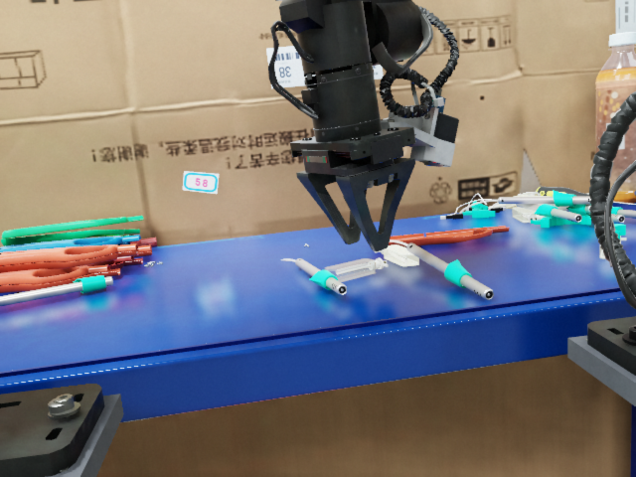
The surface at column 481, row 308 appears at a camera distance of 0.428 m.
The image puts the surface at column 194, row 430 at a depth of 0.825 m.
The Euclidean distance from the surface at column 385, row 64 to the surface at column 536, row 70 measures 0.390 m.
